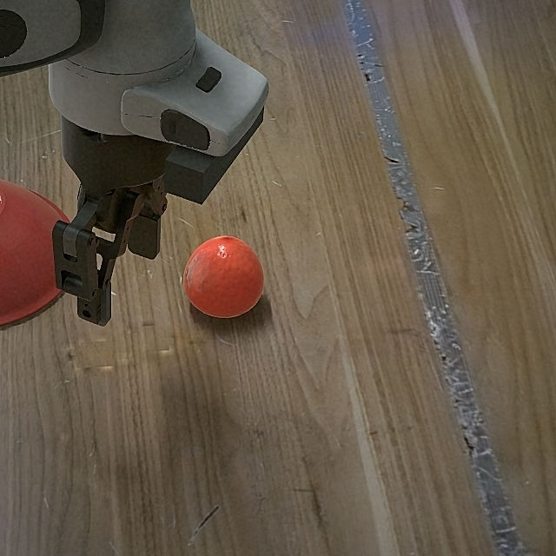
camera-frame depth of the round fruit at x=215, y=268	119.3cm.
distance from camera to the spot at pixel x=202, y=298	120.3cm.
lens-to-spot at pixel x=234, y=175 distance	134.6cm.
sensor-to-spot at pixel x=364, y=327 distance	123.2cm.
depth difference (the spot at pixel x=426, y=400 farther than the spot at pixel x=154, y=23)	25.1cm.
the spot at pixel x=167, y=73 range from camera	96.0cm.
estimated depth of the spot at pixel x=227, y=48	146.8cm.
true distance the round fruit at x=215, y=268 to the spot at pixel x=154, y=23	29.6cm.
